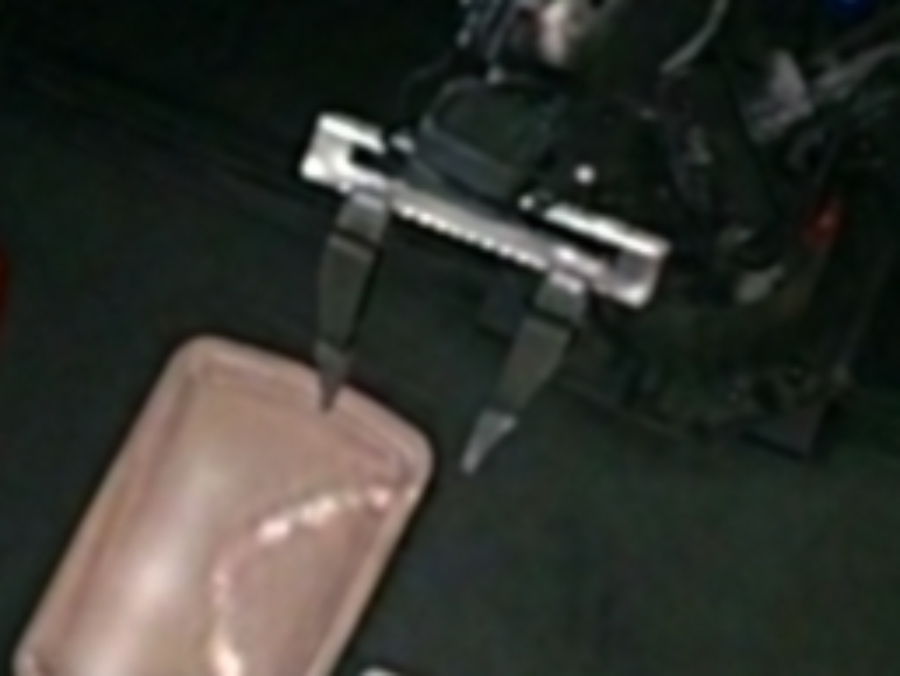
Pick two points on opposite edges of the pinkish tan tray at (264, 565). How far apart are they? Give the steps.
Actual size ~ 14.8 cm
Opposite edges: (98, 501), (350, 630)
Size in pixels = sqrt((350 - 98)**2 + (630 - 501)**2) = 283 px
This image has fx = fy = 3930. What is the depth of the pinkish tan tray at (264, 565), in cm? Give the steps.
Distance = focal length * actual size / size in pixels = 3930 * 14.8 / 283 = 205.5 cm
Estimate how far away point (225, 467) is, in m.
2.065
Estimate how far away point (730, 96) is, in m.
1.941
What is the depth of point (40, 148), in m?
2.127
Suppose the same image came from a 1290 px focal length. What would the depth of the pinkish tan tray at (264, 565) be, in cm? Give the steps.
Distance = focal length * actual size / size in pixels = 1290 * 14.8 / 283 = 67.5 cm
